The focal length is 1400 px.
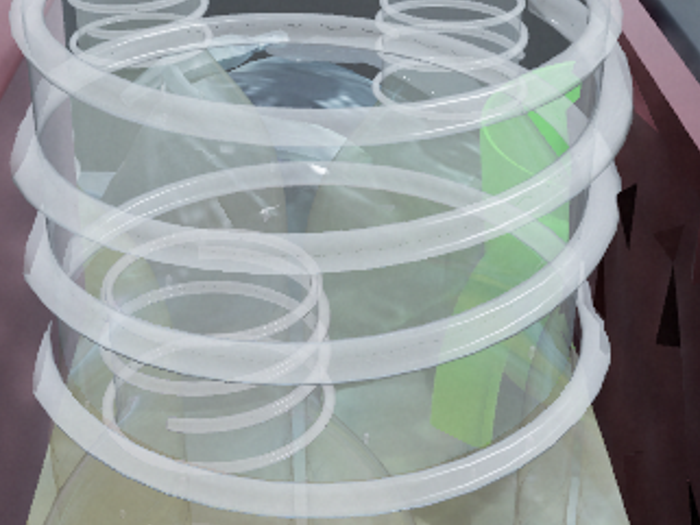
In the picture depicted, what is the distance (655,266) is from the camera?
64 mm

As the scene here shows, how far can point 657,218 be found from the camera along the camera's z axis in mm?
61

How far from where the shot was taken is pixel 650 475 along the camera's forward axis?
2.58 inches

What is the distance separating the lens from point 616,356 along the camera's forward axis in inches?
2.89

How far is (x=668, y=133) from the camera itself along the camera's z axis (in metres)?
0.062

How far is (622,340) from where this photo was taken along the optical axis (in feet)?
0.235

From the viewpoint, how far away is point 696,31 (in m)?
0.069

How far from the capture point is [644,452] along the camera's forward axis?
66 millimetres
